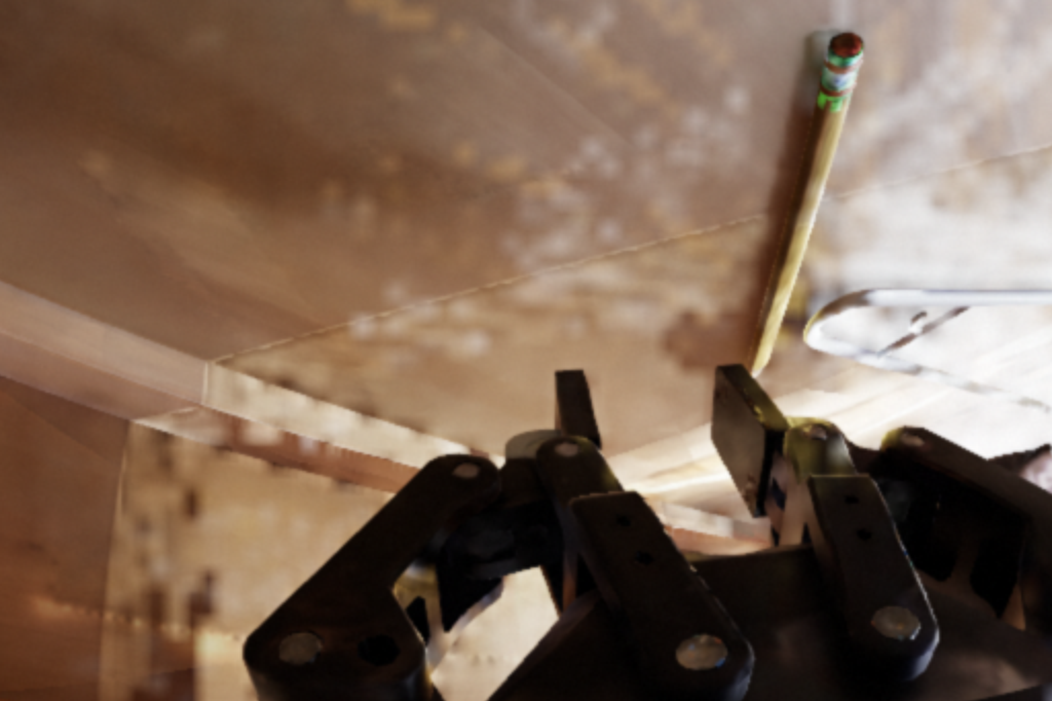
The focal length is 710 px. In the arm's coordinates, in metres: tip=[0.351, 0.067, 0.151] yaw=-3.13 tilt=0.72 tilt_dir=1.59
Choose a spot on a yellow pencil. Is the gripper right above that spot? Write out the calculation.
Yellow pencil: at (808, 179)
Spot straight below the gripper: (624, 230)
Error right in the picture ≈ 0.046 m
Error up in the picture ≈ 0.029 m
Picture right, in the arm's axes = (cos(yaw), sin(yaw)) = (cos(-3.13), sin(-3.13)) = (-1.000, -0.012)
Picture up, in the arm's axes = (-sin(yaw), cos(yaw)) = (0.012, -1.000)
Move = error right × picture right + error up × picture up = 0.046 × (-1.000, -0.012) + 0.029 × (0.012, -1.000) = (-0.046, -0.030) m
New position = tip + move = (0.351, 0.067) + (-0.046, -0.030) = (0.305, 0.037) m
Length of the move = √((-0.046)² + (-0.030)²) = 0.055 m
Lined up (within 0.02 m)? 0.055 ≥ 0.02, so no
